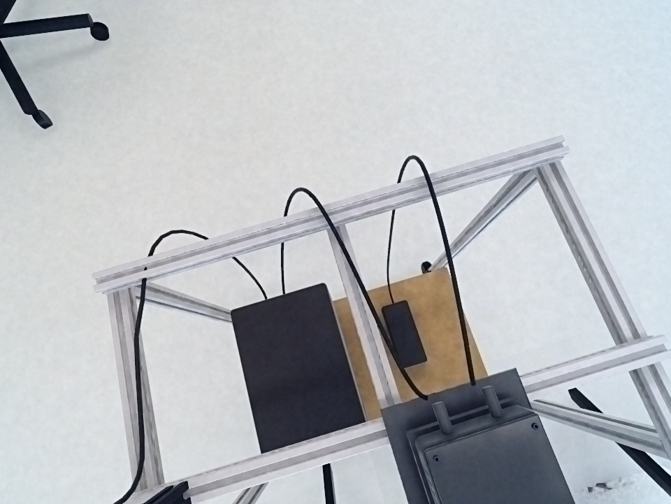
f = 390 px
i need the depth for the point at 507,501
approx. 267 mm
530 mm: is the point at 545,490 farther than that from the camera? Reply YES or NO.
NO
If you measured straight from the point at 635,345 to the point at 449,368 with a ruler, what would you get?
approx. 542 mm
what is distance of the point at 471,414 to the camera
approx. 316 mm
